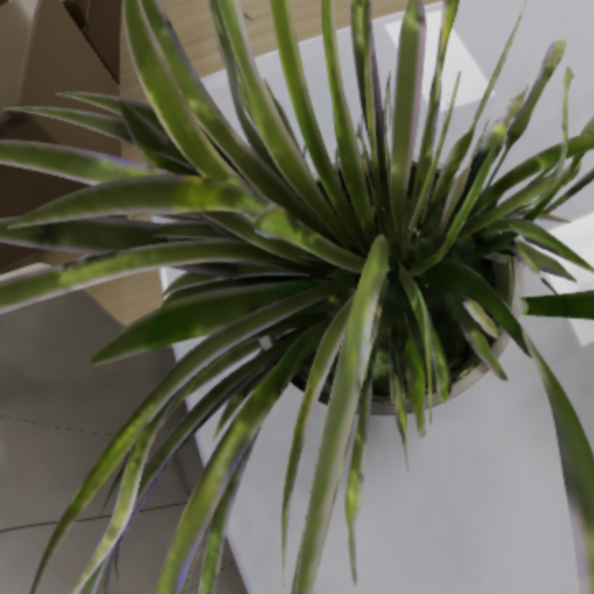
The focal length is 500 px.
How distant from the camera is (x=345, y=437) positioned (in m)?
0.084

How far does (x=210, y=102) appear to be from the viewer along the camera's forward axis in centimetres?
17.1

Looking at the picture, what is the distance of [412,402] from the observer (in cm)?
20.9

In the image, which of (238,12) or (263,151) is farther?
(263,151)

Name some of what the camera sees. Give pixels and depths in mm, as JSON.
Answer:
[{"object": "green spider plant", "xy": [355, 320], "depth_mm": 109}]

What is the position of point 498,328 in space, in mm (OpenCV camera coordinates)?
(103, 18, 242)

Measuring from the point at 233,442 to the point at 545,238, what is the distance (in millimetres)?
146

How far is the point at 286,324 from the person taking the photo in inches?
9.95

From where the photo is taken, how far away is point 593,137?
5.64 inches

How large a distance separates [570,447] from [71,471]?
0.549 meters

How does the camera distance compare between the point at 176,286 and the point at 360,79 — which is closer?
the point at 360,79

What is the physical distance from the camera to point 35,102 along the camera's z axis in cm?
97.1

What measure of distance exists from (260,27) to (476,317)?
1.632m

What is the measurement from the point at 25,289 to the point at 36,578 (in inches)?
3.08

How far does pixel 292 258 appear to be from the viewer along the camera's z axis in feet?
0.805

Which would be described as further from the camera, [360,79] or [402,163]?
[402,163]

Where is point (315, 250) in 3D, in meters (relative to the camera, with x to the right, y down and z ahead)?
(0.007, -0.017, 0.177)

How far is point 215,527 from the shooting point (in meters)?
0.202
